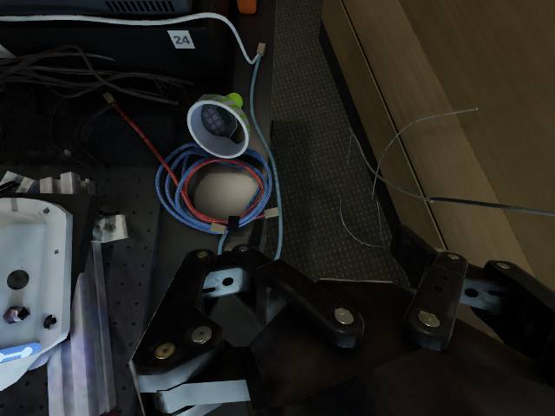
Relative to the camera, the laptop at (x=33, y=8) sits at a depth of 30 centimeters.
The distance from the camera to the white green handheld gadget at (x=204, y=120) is 35 centimeters.
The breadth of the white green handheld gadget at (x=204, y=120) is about 9 centimeters.
